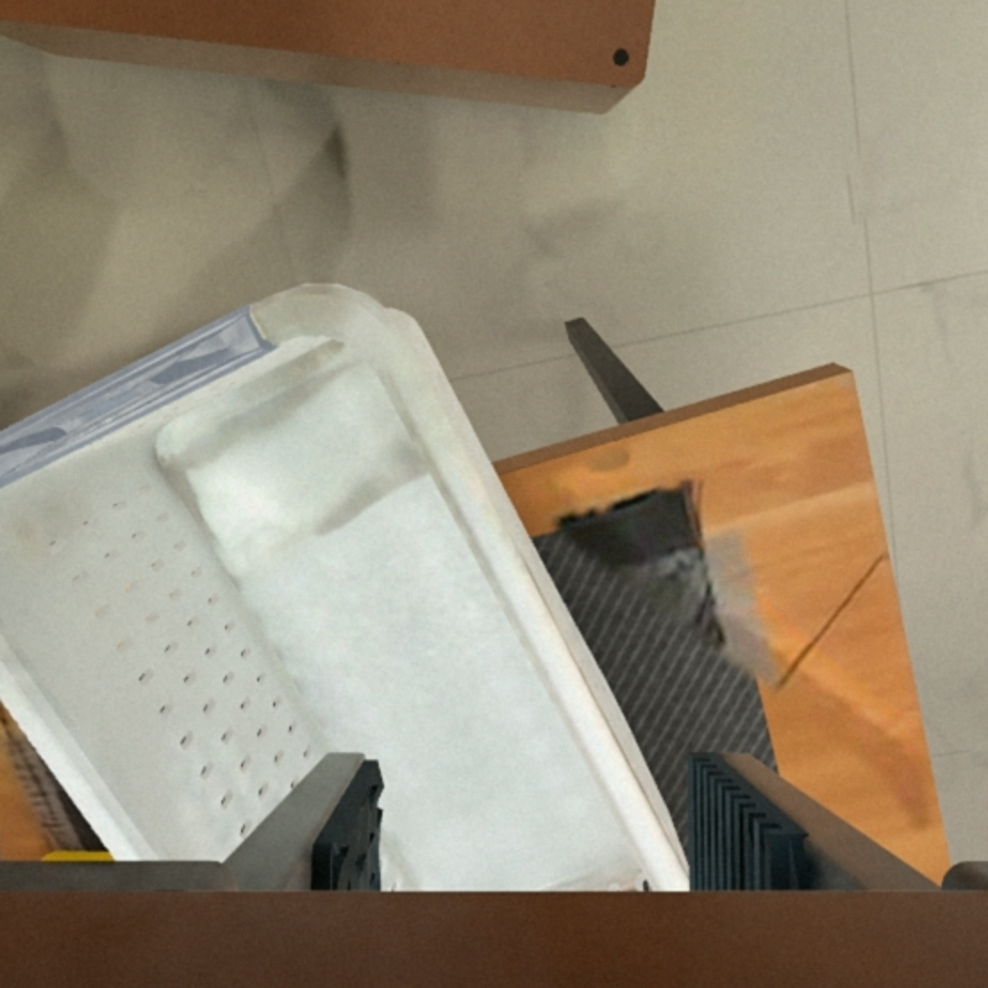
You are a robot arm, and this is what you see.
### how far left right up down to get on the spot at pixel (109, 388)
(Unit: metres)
left 0.091, up 0.077

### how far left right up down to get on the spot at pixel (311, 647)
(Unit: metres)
left 0.074, up 0.005

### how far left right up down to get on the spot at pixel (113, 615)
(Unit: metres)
left 0.117, up 0.023

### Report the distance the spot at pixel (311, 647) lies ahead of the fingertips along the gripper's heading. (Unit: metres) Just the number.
0.224

